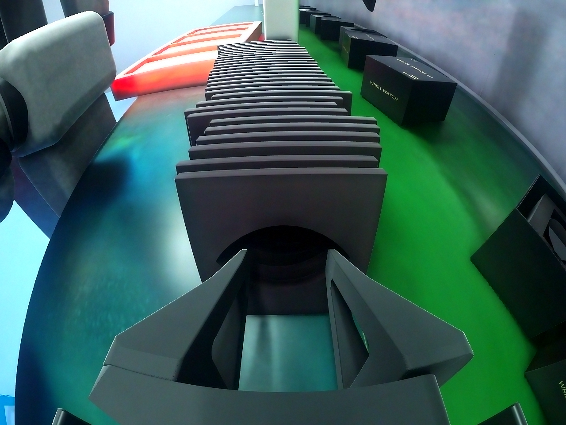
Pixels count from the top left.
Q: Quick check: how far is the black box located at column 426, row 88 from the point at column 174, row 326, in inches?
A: 13.2 inches
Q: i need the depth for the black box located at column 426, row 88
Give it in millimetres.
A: 247 millimetres
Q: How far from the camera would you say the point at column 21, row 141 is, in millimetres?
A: 149 millimetres
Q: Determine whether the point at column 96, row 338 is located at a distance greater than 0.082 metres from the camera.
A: Yes
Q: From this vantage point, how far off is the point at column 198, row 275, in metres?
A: 0.161 metres
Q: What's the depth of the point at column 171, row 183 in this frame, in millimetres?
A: 220 millimetres
